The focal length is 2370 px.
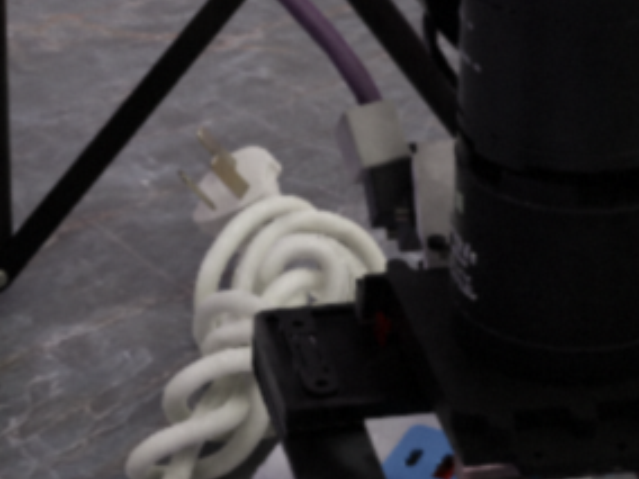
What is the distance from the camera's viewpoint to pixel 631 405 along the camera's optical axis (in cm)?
55.8

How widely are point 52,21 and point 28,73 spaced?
54mm

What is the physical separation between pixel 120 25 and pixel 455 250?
477mm

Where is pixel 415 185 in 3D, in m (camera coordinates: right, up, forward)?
(0.026, 0.015, 0.644)

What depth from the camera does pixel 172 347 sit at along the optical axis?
78.8cm

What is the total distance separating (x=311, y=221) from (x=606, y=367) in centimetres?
22.3

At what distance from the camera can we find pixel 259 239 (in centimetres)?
76.1

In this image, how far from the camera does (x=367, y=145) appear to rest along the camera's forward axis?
66.3 cm

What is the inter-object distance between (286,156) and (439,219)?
0.29 m

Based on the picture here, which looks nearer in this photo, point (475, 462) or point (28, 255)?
point (475, 462)

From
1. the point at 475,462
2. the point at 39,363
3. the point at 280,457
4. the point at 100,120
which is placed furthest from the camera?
the point at 100,120

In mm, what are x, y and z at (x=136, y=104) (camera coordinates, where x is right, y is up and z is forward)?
(-61, 45, 785)

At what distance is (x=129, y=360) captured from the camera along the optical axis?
78.0cm

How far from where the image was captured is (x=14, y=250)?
2.585 ft

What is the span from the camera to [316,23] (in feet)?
2.24

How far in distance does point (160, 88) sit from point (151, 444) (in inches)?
5.80

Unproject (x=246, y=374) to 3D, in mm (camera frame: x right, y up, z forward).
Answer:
(-22, -41, 712)

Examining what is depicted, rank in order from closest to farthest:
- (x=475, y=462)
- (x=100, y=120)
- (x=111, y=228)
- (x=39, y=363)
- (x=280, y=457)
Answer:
(x=475, y=462) → (x=280, y=457) → (x=39, y=363) → (x=111, y=228) → (x=100, y=120)

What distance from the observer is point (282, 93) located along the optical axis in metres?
0.96

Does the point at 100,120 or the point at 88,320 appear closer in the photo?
the point at 88,320

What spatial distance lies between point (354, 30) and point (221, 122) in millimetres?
108

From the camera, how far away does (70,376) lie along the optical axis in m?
0.77
